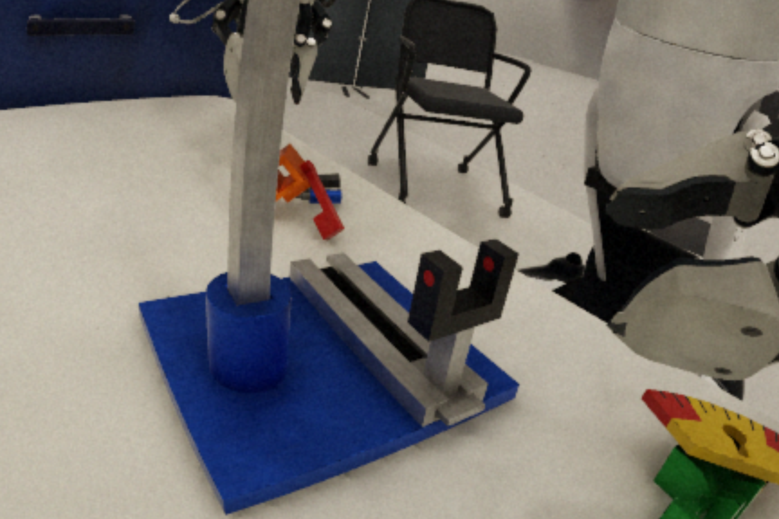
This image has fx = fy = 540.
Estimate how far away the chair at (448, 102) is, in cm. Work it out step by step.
Actual size ≈ 56.9 cm
Opposite edges: (395, 95), (522, 114)
Size in pixels = √((522 - 395)² + (114 - 95)²) = 128 px
Distance from the camera = focal length · actual size / size in pixels = 540 · 56.9 / 128 = 240.0 cm
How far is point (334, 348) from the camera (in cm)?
25.2
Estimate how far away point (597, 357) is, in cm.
31.0
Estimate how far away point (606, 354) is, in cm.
31.5
